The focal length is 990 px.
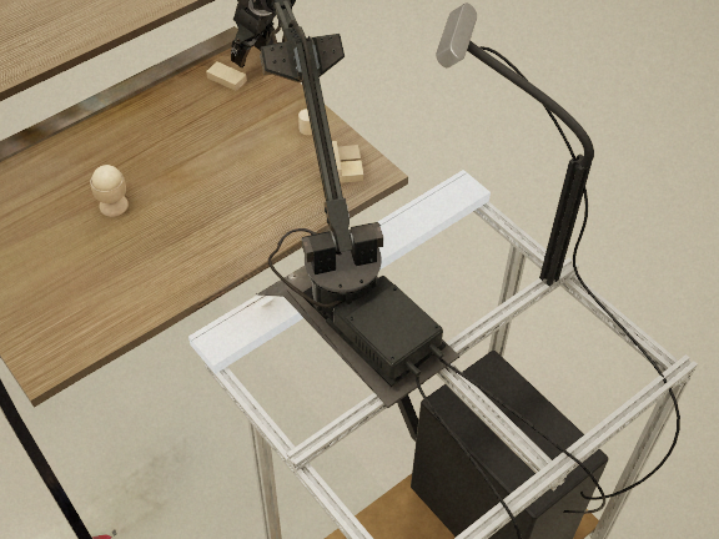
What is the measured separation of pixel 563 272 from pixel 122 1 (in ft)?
2.603

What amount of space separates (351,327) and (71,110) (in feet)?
2.087

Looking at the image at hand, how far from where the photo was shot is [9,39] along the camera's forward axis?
58.36 inches

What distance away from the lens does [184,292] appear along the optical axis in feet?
4.455

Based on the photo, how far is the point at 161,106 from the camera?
5.210 feet

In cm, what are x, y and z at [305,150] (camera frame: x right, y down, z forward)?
(-8.4, -18.4, 153.1)

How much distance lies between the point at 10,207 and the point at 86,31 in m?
0.292

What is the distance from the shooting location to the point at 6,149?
60.00 inches

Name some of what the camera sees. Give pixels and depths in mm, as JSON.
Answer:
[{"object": "wooden egg cup", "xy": [110, 206], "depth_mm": 1439}, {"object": "wooden block", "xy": [236, 81], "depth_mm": 1605}]

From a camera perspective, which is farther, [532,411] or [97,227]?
[532,411]

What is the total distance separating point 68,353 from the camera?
1293 millimetres

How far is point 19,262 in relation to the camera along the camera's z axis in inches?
54.58

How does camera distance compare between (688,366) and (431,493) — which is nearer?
(688,366)

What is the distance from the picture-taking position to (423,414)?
61.25 inches

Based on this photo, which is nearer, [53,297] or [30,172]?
[53,297]

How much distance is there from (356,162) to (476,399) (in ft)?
1.363

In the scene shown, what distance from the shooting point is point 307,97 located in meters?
1.249

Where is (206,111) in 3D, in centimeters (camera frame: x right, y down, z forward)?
(-24.5, -25.3, 158.2)
